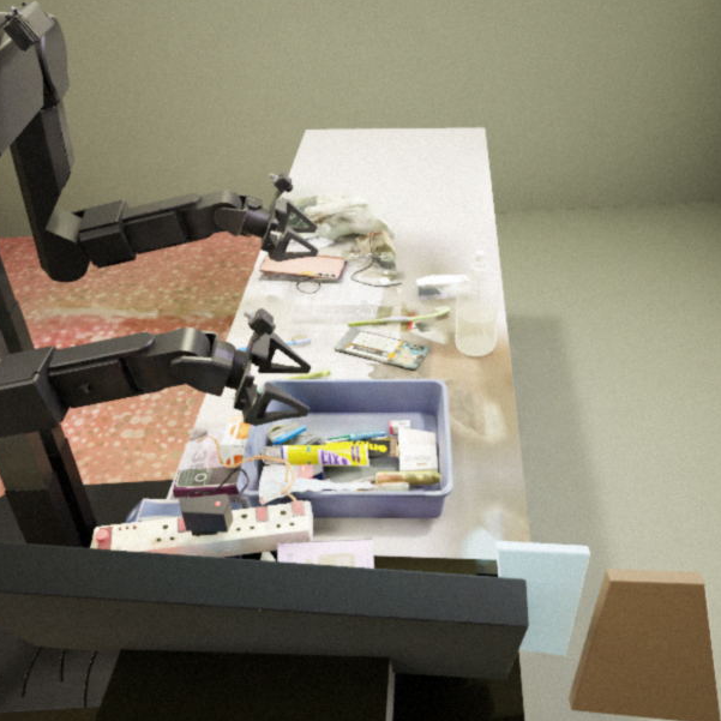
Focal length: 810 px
1. How far apart, point to point, are the white card box at (413,450) and pixel (454,395)?
About 0.6 ft
2. Out of the clear bottle at (478,340) and the screwdriver at (428,475), which is closer in?
The screwdriver
3. Could you check if the disassembled phone at (368,344) is closer to the camera than 3.3 ft?
No
